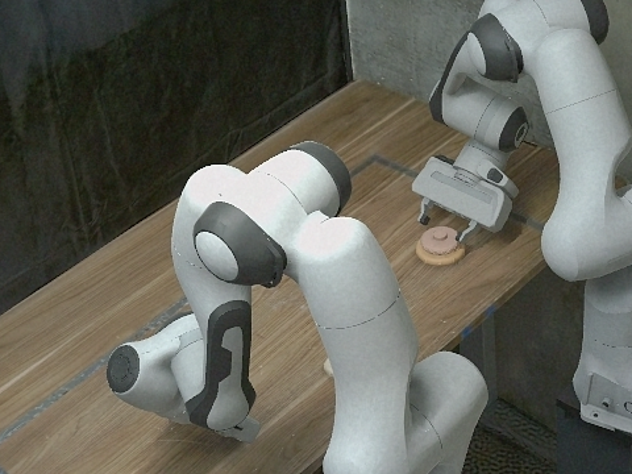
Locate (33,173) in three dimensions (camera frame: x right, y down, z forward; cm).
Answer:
(-52.3, -11.8, 228.4)

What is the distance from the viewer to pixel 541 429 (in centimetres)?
307.9

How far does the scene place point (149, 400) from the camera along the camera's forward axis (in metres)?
1.775

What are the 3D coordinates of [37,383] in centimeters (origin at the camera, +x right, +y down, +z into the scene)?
(-49.7, 26.2, 220.2)

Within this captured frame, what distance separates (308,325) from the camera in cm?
223.6

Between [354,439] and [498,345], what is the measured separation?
5.435ft

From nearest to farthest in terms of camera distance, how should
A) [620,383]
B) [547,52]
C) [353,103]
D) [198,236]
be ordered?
[198,236] → [547,52] → [620,383] → [353,103]

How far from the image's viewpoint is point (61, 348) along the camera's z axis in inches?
89.34

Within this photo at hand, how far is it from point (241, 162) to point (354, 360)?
128.3 cm

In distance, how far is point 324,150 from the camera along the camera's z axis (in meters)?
1.491

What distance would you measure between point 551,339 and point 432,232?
2.297 feet

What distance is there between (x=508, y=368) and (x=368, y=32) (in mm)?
917

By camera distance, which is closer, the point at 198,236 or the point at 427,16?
the point at 198,236

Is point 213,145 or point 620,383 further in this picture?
point 213,145

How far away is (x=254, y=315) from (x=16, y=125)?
0.550 metres

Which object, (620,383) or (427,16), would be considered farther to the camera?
(427,16)

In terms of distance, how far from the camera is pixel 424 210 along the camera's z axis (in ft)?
7.741

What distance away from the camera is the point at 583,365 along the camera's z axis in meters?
1.958

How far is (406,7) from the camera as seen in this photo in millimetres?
2678

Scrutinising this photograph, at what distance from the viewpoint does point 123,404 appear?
2.134 meters

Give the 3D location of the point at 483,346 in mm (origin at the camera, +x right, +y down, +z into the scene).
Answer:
(411, 269, 3021)

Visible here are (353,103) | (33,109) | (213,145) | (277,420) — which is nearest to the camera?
(277,420)

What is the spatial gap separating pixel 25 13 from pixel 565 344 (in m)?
1.466
